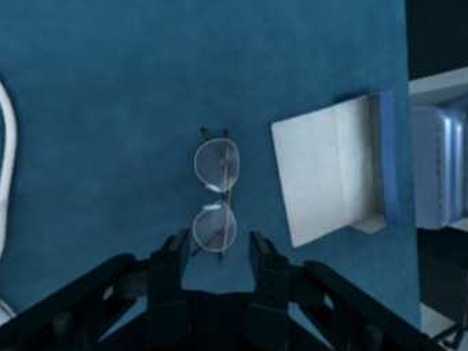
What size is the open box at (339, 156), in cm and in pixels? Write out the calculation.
Real size ≈ 16.0 cm
Edge pixels: (331, 106), (352, 228)
Apparent size = sqrt((352 - 331)^2 + (228 - 106)^2) = 124 px
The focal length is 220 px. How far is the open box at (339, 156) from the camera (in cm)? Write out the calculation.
Depth = focal length * real size / apparent size = 220 * 16.0 / 124 = 28.4 cm
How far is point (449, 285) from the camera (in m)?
0.448
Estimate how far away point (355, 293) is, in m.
0.087
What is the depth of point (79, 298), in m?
0.080
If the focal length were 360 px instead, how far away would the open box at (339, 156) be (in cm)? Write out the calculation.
Depth = focal length * real size / apparent size = 360 * 16.0 / 124 = 46.5 cm
